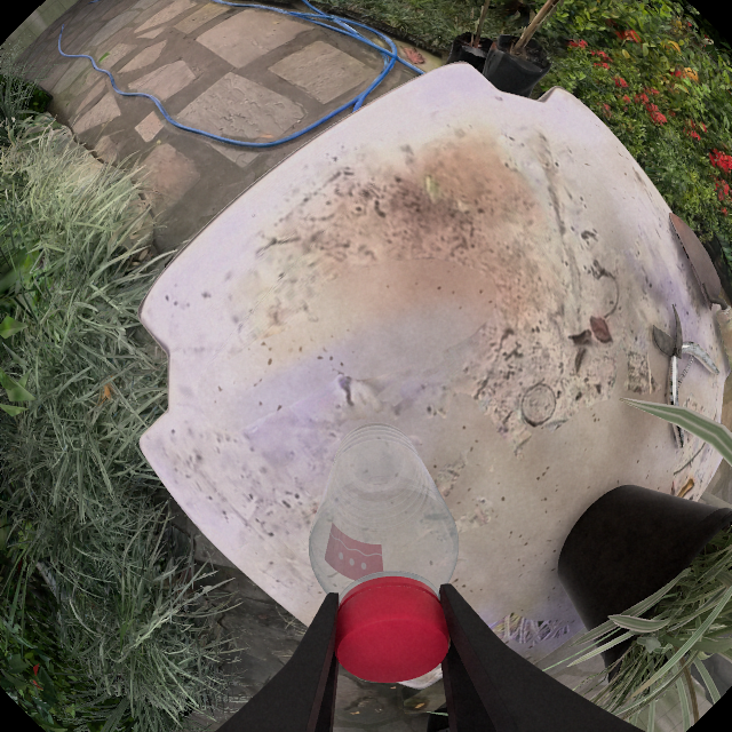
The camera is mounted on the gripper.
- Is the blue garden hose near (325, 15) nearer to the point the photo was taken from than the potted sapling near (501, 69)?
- No.
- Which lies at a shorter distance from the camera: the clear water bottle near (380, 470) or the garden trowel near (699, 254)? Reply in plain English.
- For the clear water bottle near (380, 470) versus the garden trowel near (699, 254), closer to the camera is the clear water bottle.
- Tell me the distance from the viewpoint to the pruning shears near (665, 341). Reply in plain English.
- The picture puts the pruning shears near (665, 341) at a depth of 0.277 meters.
